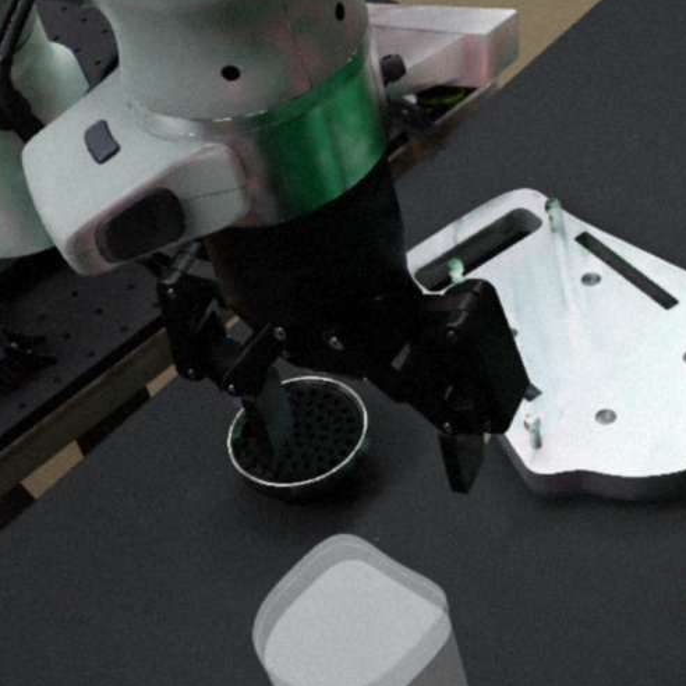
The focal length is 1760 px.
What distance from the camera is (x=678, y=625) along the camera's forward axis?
0.982 meters

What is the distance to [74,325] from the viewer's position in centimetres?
124.7

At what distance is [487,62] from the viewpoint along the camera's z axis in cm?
66.5

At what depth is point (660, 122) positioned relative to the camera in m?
1.285

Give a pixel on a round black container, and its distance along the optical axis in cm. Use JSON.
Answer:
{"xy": [307, 492], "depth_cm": 106.9}

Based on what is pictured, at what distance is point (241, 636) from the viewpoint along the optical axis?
3.407 feet

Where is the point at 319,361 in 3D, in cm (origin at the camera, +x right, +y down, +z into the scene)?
(-0.9, 0.8, 70.7)

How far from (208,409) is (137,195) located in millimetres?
586

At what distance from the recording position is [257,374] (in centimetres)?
72.0

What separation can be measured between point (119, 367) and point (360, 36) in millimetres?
663

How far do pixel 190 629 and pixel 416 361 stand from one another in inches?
16.12

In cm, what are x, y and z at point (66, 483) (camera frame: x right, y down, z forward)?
(-18.2, 9.2, 115.4)

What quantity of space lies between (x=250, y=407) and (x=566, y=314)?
0.431m

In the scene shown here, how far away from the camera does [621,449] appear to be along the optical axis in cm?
104.9

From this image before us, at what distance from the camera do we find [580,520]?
1.048 metres

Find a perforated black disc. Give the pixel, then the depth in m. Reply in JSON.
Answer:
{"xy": [356, 414], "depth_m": 1.097}
